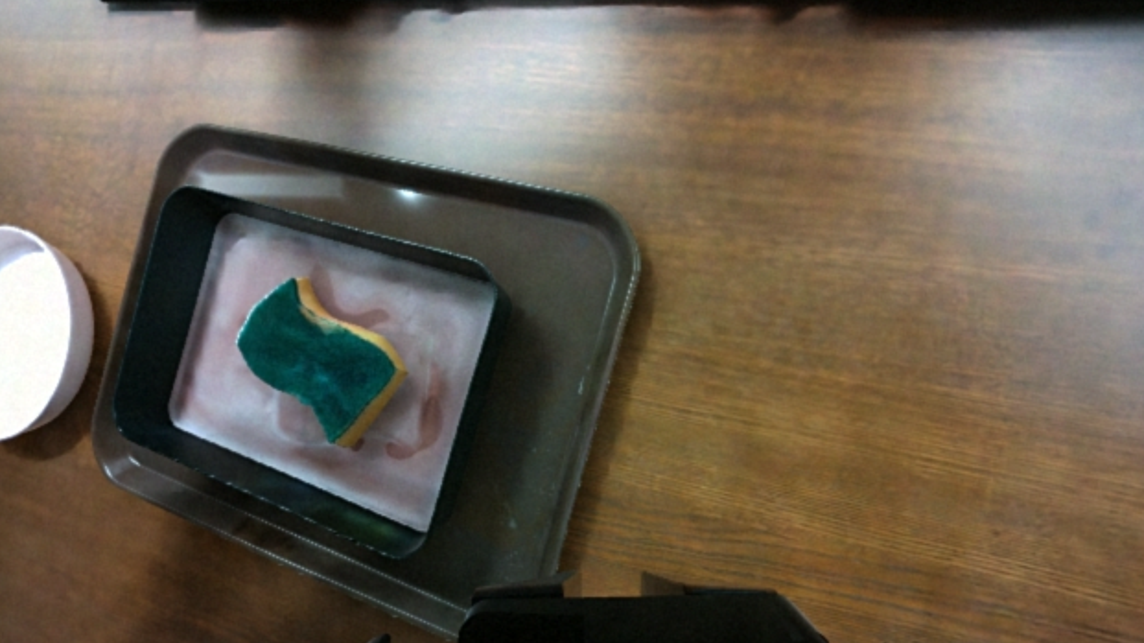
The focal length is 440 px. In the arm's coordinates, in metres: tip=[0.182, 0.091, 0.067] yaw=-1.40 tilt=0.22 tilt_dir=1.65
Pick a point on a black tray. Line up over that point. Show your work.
Black tray: pixel (214, 257)
Spot straight below the gripper: (642, 513)
Offset right in the picture ≈ -0.327 m
Offset up in the picture ≈ 0.180 m
Picture right, in the arm's axes = (cos(yaw), sin(yaw)) = (cos(-1.40), sin(-1.40)) = (0.170, -0.985)
Picture up, in the arm's axes = (-sin(yaw), cos(yaw)) = (0.985, 0.170)
Move = offset right × picture right + offset up × picture up = -0.327 × (0.170, -0.985) + 0.180 × (0.985, 0.170) = (0.122, 0.353) m
Target = tip + move = (0.182, 0.091) + (0.122, 0.353) = (0.304, 0.444) m
Distance to move = √(0.122² + 0.353²) = 0.373 m
Lined up to begin with (within 0.02 m)? 0.373 ≥ 0.02, so no
